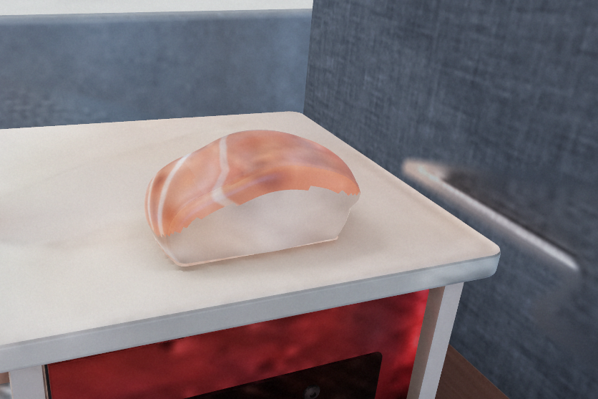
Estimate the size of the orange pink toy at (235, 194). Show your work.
True size ≈ 5.8 cm
Endpoints: (144, 211), (352, 173)
Size in the image = √((352 − 144)² + (211 − 173)²) = 211 px
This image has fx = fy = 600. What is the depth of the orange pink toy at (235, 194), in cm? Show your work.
Depth = focal length × true size ÷ size in the image = 600 × 5.8 ÷ 211 = 16.5 cm
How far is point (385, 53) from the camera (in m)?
0.330
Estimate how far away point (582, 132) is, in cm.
22.5
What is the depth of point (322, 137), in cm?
25.9
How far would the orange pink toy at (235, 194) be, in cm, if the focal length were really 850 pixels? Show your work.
Depth = focal length × true size ÷ size in the image = 850 × 5.8 ÷ 211 = 23.4 cm
